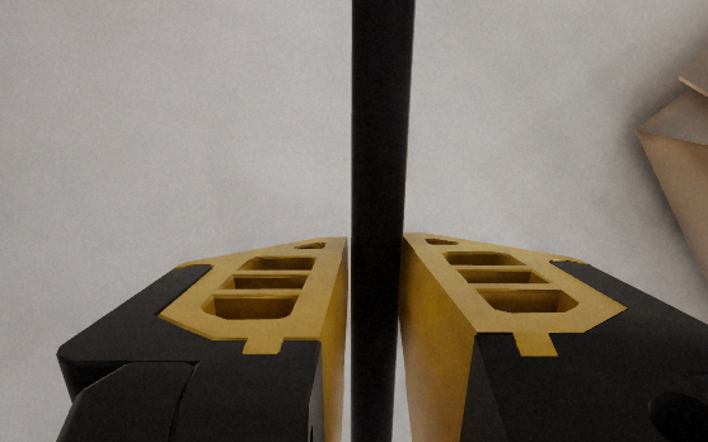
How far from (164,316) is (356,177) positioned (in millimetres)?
48

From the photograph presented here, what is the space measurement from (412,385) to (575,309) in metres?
0.044

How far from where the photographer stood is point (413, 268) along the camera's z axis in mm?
100

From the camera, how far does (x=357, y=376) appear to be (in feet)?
0.419

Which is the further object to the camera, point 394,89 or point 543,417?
point 394,89

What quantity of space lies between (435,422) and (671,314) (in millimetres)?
35

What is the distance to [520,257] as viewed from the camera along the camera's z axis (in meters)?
0.095

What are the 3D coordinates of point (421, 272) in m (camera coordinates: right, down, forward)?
(0.010, 0.008, 0.093)

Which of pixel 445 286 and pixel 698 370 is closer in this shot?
pixel 698 370

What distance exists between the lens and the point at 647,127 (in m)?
0.240

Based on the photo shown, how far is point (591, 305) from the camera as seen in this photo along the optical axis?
0.069 m

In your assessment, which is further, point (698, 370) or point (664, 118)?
point (664, 118)

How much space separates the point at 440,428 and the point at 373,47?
0.185ft

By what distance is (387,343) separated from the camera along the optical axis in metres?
0.122

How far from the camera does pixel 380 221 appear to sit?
0.107 metres

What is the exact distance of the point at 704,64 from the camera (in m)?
0.226

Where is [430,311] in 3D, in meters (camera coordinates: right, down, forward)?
(0.011, 0.013, 0.086)

